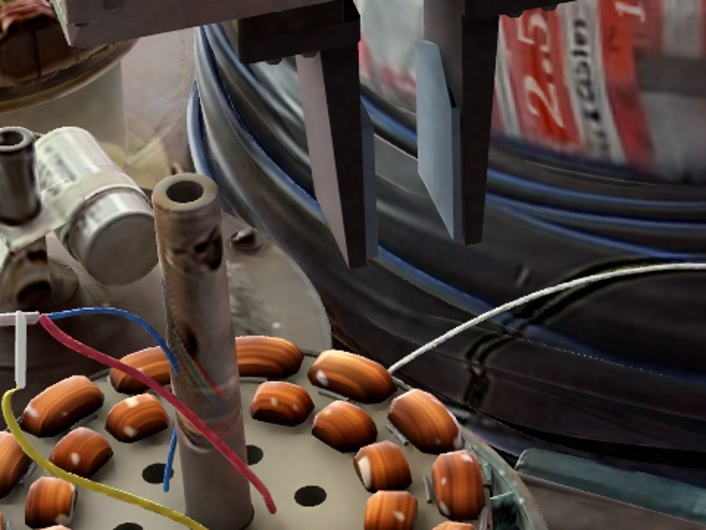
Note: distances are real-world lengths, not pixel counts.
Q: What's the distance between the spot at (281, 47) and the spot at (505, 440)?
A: 13.6 in.
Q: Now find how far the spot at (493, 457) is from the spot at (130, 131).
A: 16.8 in.
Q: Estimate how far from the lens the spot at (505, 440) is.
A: 40.3 in.
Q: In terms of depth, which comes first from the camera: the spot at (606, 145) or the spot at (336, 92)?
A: The spot at (336, 92).
